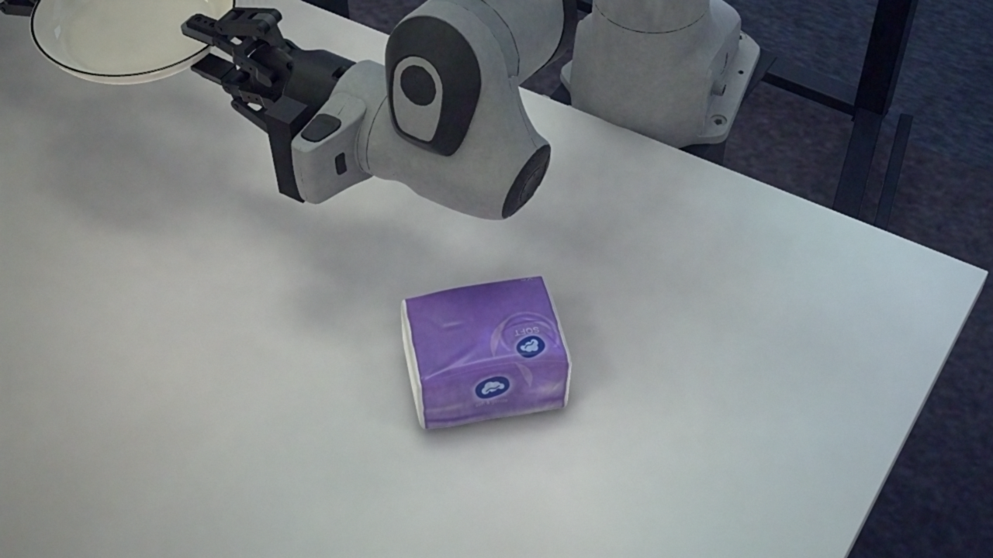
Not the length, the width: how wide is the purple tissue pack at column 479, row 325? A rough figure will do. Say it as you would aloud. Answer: Thirteen centimetres.
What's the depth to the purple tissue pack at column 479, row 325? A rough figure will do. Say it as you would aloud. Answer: One hundred twenty centimetres.
